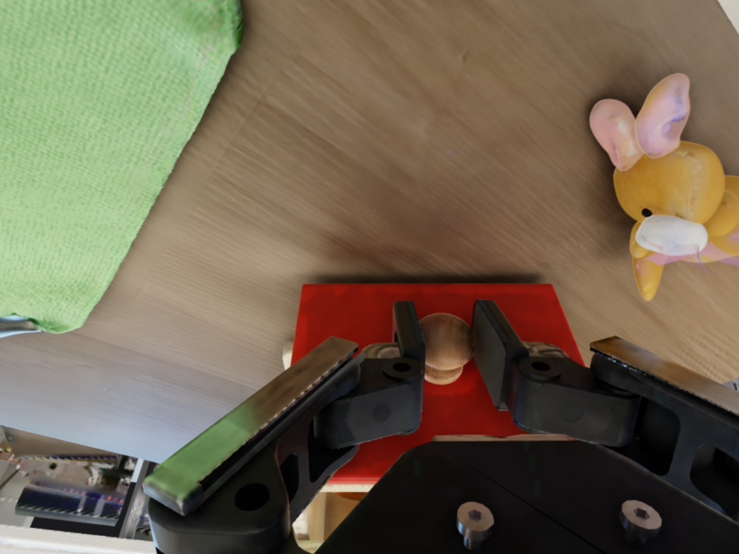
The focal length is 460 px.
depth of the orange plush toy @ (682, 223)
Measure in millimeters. It's about 149mm away.
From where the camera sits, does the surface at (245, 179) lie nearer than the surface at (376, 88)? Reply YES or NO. NO
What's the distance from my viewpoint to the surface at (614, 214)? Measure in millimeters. 189mm from the camera.
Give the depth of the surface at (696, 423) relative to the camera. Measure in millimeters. About 102mm.
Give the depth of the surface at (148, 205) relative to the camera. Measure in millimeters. It's roughly 180mm from the lens.
